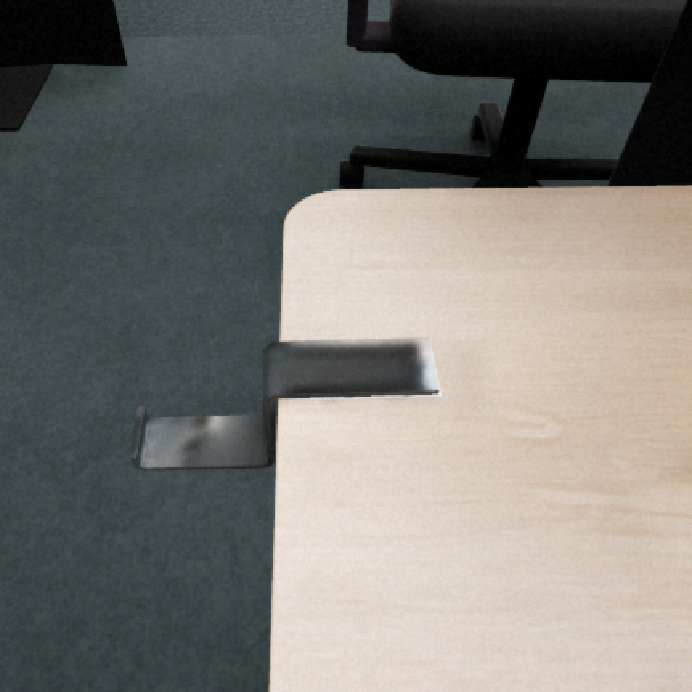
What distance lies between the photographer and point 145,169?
1.326m

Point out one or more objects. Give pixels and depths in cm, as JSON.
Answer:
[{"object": "metal table clamp", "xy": [305, 365], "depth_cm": 17.3}]

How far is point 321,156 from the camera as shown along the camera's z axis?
1379mm

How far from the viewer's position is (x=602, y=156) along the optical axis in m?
1.411

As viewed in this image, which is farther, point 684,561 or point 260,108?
point 260,108

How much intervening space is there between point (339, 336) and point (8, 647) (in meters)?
0.723

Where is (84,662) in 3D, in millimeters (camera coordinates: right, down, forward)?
(-297, 359, 680)

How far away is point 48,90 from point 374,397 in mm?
1692

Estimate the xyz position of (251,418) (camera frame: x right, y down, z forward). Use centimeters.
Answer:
(-3.1, 2.4, 20.3)

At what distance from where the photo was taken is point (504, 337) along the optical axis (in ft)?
0.614

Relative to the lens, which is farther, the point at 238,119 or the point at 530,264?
the point at 238,119

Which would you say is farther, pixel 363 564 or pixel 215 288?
pixel 215 288

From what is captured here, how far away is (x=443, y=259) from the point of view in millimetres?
209

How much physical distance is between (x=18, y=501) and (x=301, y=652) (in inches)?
32.17

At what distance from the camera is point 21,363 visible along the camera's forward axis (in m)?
0.961

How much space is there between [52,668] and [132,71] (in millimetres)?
1446

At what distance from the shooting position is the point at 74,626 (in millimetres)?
705

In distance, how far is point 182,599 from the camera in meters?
0.735
